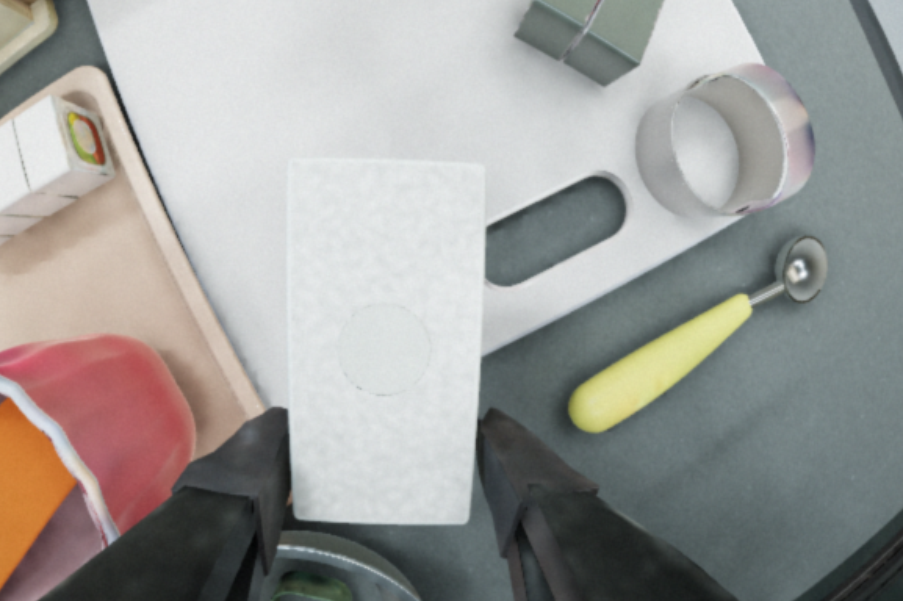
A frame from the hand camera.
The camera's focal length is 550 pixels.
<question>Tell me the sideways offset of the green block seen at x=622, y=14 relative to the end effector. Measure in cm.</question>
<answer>8.5 cm right.</answer>
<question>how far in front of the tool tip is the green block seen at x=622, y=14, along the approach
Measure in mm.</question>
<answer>Approx. 114 mm.</answer>
